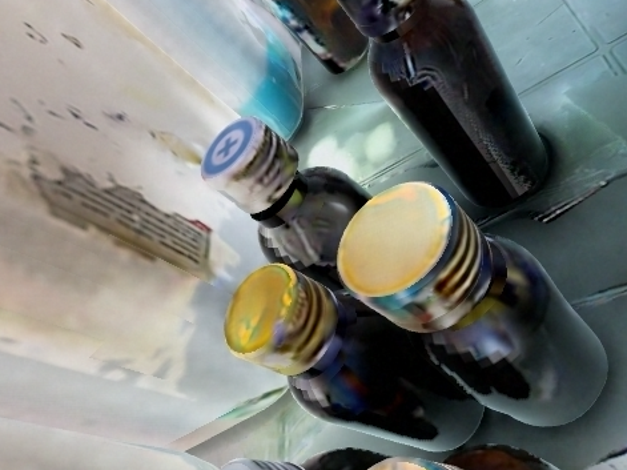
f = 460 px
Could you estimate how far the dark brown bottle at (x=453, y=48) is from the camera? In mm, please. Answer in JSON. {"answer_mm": 156}
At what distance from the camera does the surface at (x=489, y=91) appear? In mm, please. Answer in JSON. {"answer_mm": 169}
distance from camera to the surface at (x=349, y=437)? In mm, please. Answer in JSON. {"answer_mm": 210}
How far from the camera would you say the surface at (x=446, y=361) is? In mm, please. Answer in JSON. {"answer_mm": 112}
